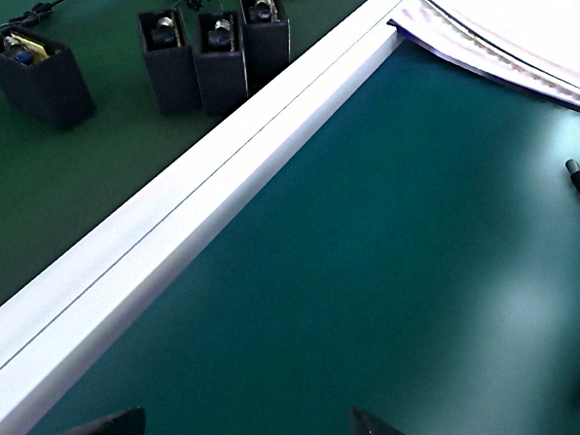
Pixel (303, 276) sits 18.7cm from the camera.
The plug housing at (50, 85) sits 23.6cm from the camera.
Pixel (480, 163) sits 23.2cm from the camera.
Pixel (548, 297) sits 17.7cm from the camera.
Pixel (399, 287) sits 18.2cm from the camera.
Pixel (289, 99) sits 24.5cm from the camera.
